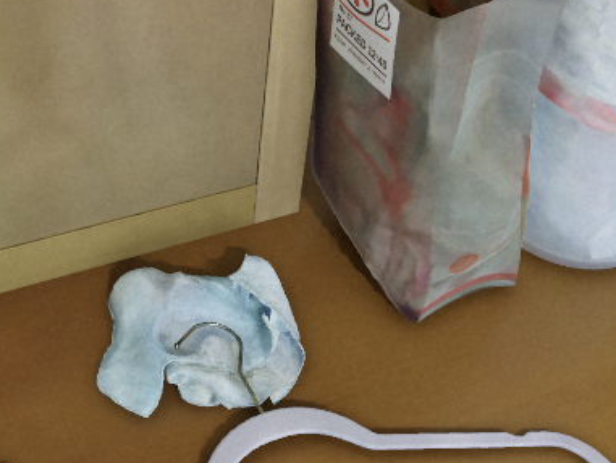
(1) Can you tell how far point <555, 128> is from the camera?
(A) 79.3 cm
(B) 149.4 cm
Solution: A
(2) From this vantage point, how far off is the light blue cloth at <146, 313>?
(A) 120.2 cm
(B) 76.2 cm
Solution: B
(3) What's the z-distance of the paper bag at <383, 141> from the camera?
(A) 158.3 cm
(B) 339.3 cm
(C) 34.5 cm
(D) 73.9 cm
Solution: D
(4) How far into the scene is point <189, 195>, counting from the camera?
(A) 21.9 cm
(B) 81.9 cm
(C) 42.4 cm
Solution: B
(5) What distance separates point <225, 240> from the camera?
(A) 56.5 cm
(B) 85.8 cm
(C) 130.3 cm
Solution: B
